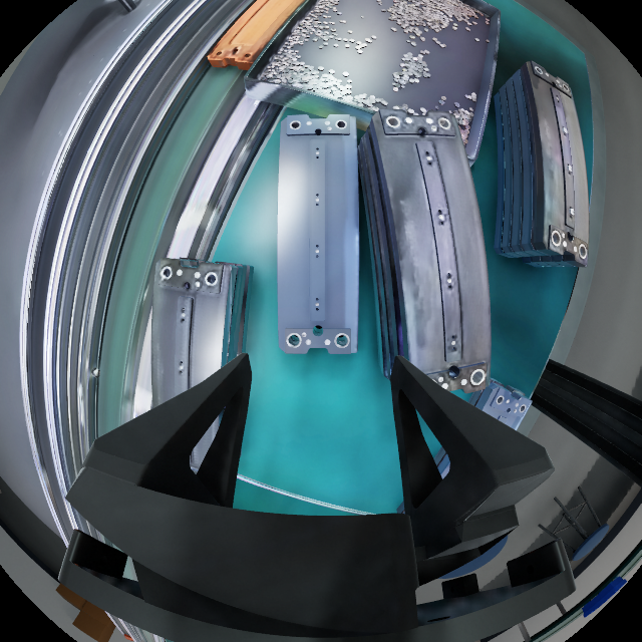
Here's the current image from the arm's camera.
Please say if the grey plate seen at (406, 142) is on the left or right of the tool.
Should be right.
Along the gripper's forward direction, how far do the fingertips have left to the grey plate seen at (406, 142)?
Around 7.0 cm forward.
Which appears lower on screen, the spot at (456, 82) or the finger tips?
In the photo, the finger tips appear lower than the spot at (456, 82).
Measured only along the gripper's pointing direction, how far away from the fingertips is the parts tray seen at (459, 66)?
About 17.4 cm along the axis.
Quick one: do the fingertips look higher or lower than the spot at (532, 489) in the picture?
In the picture, the fingertips appear higher than the spot at (532, 489).
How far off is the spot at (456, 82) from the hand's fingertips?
Approximately 26.4 cm.
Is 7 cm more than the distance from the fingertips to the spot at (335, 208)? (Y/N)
N
